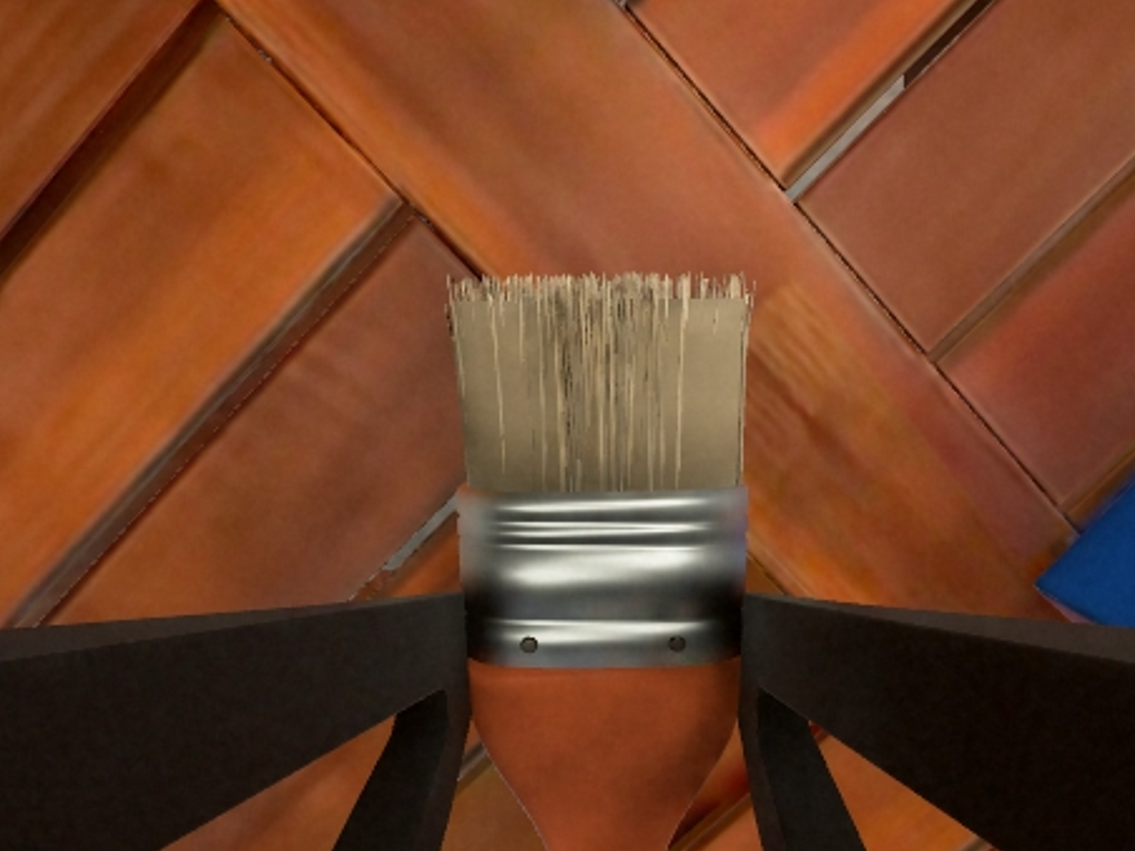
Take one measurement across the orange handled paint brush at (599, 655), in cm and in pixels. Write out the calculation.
Real size ≈ 3.4 cm
Edge pixels: (467, 655), (740, 655)
Size in the image = 740 − 467 = 273 px
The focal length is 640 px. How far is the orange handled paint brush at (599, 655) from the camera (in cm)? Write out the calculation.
Distance = focal length × real size ÷ size in the image = 640 × 3.4 ÷ 273 = 8.0 cm
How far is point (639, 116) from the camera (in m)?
0.111
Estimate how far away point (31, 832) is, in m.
0.024
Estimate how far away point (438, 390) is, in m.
0.118
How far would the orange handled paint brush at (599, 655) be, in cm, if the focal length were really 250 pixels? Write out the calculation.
Distance = focal length × real size ÷ size in the image = 250 × 3.4 ÷ 273 = 3.1 cm
